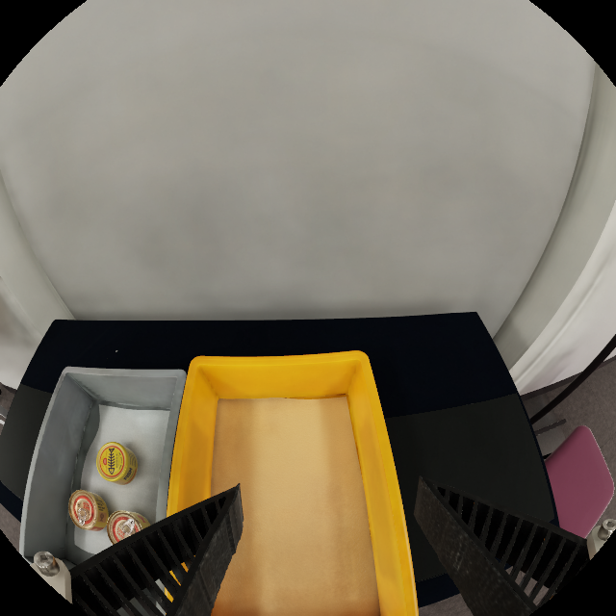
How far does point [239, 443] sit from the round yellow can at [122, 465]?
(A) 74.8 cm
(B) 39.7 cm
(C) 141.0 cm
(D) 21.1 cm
(D) 21.1 cm

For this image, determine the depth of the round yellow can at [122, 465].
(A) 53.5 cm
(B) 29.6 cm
(B) 29.6 cm

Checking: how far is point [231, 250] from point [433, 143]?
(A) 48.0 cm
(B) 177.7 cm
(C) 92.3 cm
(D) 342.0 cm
(A) 48.0 cm

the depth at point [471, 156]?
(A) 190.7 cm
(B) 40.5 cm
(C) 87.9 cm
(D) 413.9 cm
(B) 40.5 cm

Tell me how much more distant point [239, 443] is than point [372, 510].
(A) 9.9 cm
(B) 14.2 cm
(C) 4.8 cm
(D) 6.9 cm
(A) 9.9 cm

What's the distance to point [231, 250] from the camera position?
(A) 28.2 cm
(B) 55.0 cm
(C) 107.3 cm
(B) 55.0 cm

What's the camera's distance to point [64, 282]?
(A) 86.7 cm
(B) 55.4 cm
(B) 55.4 cm

